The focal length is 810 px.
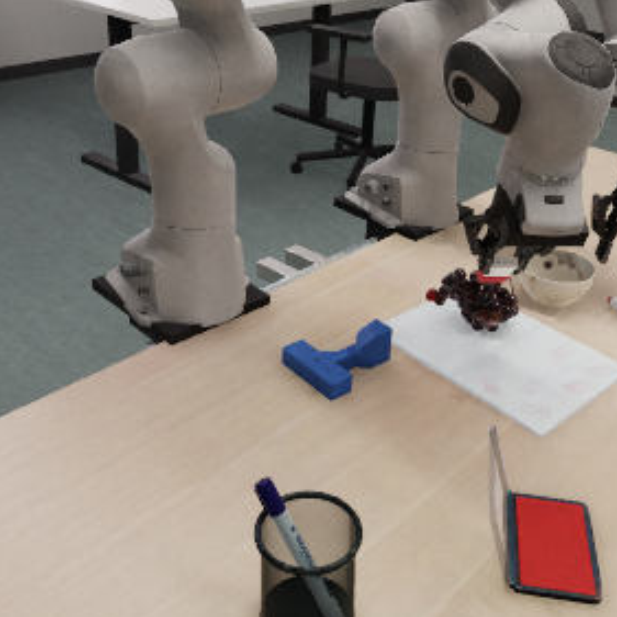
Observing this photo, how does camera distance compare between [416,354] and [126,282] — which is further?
[126,282]

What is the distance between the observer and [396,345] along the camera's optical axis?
3.647 feet

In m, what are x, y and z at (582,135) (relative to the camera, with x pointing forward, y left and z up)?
(0.770, -0.270, 0.170)

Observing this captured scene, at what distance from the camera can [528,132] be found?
2.600 feet

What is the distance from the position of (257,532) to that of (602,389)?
548 millimetres

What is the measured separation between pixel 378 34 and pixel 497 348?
1.735ft

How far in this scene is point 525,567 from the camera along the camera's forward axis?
78.2 cm

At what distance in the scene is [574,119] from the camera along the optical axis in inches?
29.62

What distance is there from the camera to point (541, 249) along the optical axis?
980mm

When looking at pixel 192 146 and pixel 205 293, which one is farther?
pixel 205 293

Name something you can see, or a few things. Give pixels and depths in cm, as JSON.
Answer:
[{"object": "blue toy", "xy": [330, 380], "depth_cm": 100.0}, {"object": "white paper", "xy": [519, 352], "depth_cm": 109.9}, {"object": "dark purple grapes", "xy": [470, 301], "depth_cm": 113.3}]

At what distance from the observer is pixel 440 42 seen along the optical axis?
124.4 centimetres

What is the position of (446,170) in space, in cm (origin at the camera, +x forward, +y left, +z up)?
(138.8, -24.1, 24.1)

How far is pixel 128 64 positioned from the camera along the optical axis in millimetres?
909

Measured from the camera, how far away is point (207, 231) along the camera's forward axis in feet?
3.52

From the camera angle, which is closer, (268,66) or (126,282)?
(268,66)

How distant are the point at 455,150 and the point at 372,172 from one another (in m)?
0.16

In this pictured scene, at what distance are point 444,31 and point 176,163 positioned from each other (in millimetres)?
515
